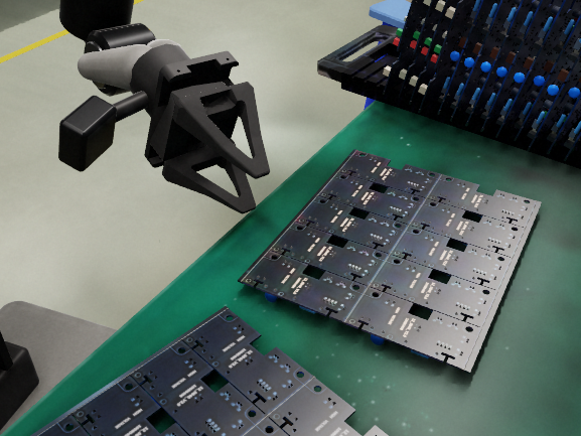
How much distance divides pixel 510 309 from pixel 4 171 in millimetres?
1741

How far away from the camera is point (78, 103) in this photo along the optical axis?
87.00 inches

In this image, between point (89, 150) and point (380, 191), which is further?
point (380, 191)

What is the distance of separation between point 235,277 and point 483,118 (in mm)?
296

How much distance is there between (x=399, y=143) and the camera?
0.635m

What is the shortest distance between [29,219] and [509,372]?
153.5 centimetres

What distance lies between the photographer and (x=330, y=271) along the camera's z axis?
0.475 metres

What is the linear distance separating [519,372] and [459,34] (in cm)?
33.3

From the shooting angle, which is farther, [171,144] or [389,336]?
[171,144]

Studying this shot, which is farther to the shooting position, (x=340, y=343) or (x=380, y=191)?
(x=380, y=191)

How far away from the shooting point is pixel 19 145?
6.552 ft

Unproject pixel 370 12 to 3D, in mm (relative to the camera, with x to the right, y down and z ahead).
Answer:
(200, -516, 1639)

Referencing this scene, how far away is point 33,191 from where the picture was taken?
1806 millimetres

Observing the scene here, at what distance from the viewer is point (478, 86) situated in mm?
646

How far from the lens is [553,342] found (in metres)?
0.437

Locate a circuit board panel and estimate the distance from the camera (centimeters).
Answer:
(445, 310), 44.4 centimeters

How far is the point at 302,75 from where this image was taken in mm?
2375

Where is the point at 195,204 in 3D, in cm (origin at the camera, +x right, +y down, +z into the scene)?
(-25.5, -3.5, 175.7)
